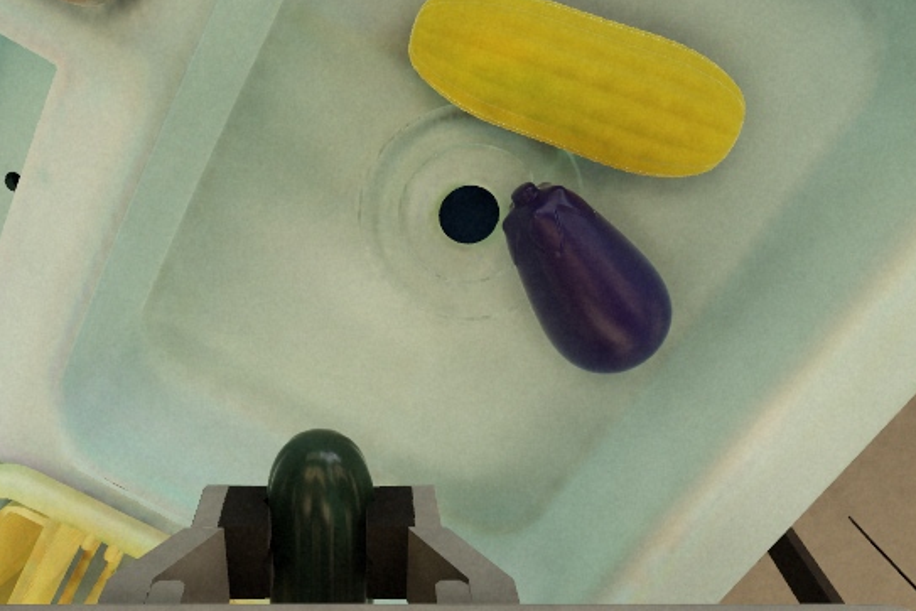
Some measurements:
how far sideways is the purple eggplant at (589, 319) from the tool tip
right by 2.7 inches

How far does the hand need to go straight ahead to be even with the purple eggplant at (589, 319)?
approx. 2.1 inches

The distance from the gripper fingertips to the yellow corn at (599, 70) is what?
approx. 4.8 inches

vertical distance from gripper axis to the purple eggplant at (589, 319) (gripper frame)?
up by 0.9 inches

